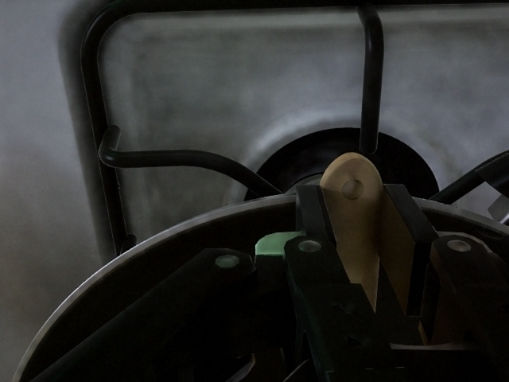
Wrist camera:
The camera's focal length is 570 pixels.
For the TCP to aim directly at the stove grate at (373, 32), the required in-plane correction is 1 centimetre to the right and 5 centimetres up.
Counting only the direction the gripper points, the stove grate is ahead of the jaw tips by 5 centimetres.
